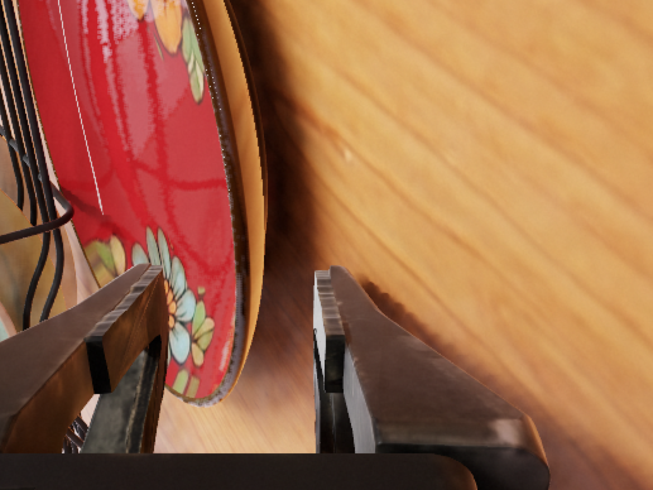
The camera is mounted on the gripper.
How far into the scene is pixel (4, 287), counting from the camera?
30.8cm.
At what distance from the camera does pixel (634, 310) appear?
I'd say 11.1cm.
Please verify whether the lens is less than 9.9cm from pixel (571, 368). Yes or no?
no
Depth-wise, pixel (221, 282) or pixel (107, 168): which comes first?
Closer: pixel (221, 282)
Which lies at the greater depth: pixel (402, 389) or pixel (277, 307)?
Pixel (277, 307) is the more distant one.
Tell me the distance between pixel (571, 368) and pixel (221, 282).
I get 11.2cm.
